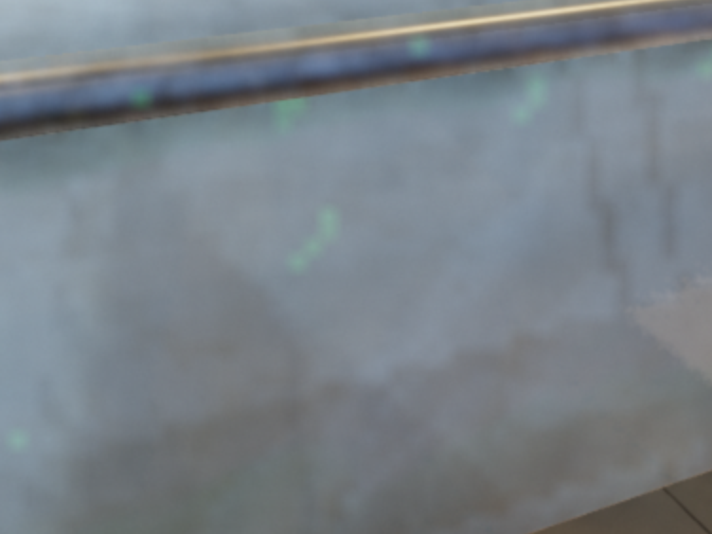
<question>Depth of the surface at (481, 211) from the viewer (millimeters)? Digits only.</question>
<answer>392</answer>
<question>what depth is the surface at (622, 480) at
Give it in millimeters. Digits only.</question>
<answer>521</answer>
<question>Please tell me the depth of the surface at (434, 218) as seen from the camera. Give it in millimeters. Digits only.</question>
<answer>383</answer>
<question>What is the Euclidean distance between the surface at (6, 296) and the surface at (211, 173) (millimeters)? Digits only.</question>
<answer>47</answer>
